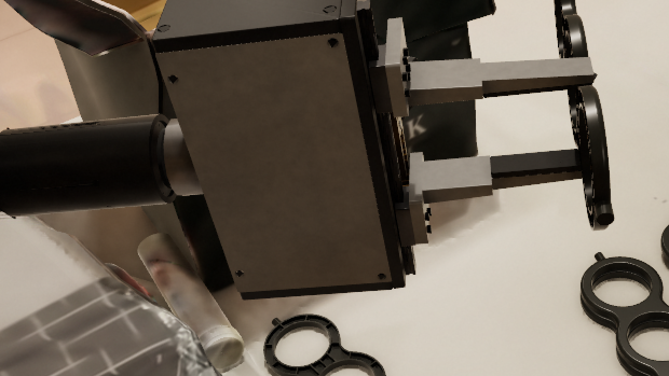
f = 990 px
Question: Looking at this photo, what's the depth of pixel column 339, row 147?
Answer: 16.6 inches.

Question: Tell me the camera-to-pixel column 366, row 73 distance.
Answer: 15.7 inches.

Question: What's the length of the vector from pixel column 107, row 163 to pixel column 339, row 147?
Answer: 4.2 inches.

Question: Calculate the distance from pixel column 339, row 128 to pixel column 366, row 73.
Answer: 1.1 inches.

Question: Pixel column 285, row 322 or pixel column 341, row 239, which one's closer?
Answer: Pixel column 341, row 239.

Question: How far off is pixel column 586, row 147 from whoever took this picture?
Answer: 16.9 inches.

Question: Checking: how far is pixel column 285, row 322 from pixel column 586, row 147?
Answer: 15.9 inches.

